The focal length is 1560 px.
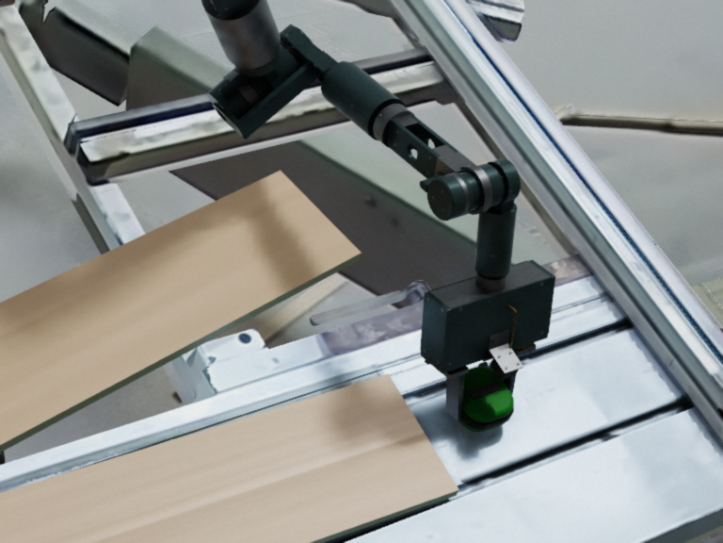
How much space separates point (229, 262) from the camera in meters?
1.864

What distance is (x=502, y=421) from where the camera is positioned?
1799 millimetres

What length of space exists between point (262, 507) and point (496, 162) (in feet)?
1.463

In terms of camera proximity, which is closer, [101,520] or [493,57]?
[101,520]

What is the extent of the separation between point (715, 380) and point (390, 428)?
408mm

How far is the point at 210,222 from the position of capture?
6.226ft

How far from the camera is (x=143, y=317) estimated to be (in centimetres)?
178.2

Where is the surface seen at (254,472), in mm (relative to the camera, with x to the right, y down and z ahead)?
(-117, 219, 1699)

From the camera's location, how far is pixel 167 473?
1673 millimetres

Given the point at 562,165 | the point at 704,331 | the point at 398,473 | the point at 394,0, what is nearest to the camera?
the point at 398,473

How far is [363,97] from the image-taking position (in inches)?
68.65

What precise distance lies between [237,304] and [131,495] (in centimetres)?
28.5

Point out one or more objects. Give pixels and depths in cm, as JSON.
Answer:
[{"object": "silver crosscut fence bar", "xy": [651, 287], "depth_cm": 195.1}, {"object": "light wooden plank", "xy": [295, 246], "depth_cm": 190.5}]

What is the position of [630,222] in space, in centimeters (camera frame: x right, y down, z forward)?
(34.8, -6.4, 201.9)

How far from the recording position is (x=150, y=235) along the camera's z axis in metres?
1.863

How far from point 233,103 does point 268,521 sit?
491mm

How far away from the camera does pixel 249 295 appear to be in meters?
1.839

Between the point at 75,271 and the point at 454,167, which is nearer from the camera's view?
the point at 454,167
